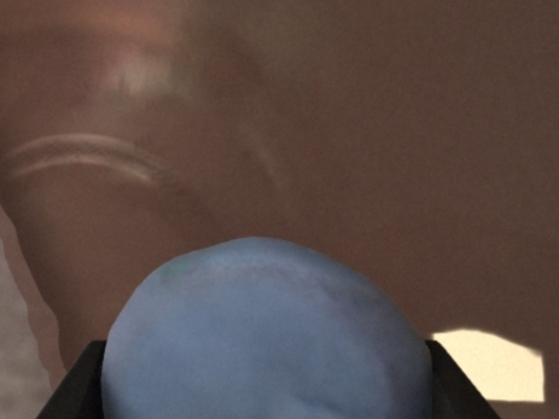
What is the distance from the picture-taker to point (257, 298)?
0.289 feet

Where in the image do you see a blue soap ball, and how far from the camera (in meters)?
(249, 343), 0.088 meters

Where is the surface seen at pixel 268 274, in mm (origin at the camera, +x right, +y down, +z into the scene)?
(-2, 10, 89)

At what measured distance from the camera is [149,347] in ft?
0.294

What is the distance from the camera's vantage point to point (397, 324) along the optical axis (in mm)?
95

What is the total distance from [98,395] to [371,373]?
1.71 inches

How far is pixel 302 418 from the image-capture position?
89mm

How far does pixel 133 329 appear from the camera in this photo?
0.300 ft

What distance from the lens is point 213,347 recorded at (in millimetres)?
87

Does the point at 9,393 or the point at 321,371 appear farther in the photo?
the point at 9,393

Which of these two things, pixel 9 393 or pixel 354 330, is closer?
pixel 354 330

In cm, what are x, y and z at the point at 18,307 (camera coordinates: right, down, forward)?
(-6.2, 2.3, 13.8)

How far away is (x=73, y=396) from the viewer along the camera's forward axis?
8.8 cm

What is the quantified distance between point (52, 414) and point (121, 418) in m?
0.012

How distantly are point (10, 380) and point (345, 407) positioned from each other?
9.3cm

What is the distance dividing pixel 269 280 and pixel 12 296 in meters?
0.079

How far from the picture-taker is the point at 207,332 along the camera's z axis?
0.287 feet

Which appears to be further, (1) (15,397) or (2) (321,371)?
(1) (15,397)
